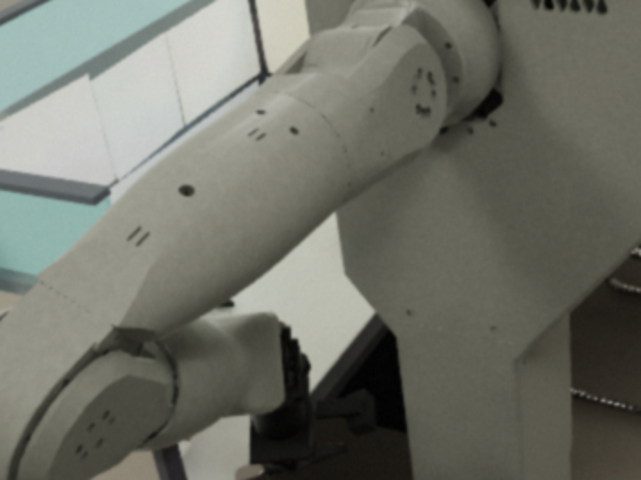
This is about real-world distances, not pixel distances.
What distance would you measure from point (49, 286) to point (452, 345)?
0.662 meters

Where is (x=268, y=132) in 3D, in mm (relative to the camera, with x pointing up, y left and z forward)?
(78, 38, 828)

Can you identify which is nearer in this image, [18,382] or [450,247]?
[18,382]

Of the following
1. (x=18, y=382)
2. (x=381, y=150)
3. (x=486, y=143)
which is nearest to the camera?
(x=18, y=382)

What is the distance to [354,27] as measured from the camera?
100.9 centimetres

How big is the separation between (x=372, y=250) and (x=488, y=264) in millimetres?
143

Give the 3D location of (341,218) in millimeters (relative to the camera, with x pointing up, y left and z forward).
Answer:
(24, -24, 1267)

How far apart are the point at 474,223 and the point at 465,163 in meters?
0.072

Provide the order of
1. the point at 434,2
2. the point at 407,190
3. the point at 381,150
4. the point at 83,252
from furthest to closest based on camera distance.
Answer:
the point at 407,190, the point at 434,2, the point at 381,150, the point at 83,252

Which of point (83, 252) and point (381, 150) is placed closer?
point (83, 252)

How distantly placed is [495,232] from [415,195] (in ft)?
0.315

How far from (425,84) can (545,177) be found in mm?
196

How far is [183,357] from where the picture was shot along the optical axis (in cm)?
83.6

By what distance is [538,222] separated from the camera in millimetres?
1135

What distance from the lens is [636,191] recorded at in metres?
1.060

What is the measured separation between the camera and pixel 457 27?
102.0cm

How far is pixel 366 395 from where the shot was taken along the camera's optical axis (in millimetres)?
1228

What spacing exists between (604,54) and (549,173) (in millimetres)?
143

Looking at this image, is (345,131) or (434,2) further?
(434,2)

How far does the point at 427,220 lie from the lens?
1.207 meters

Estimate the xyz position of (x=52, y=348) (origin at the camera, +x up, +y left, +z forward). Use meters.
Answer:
(-0.065, 0.159, 0.684)

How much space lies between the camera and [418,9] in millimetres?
1014

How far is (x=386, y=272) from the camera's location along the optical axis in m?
1.274
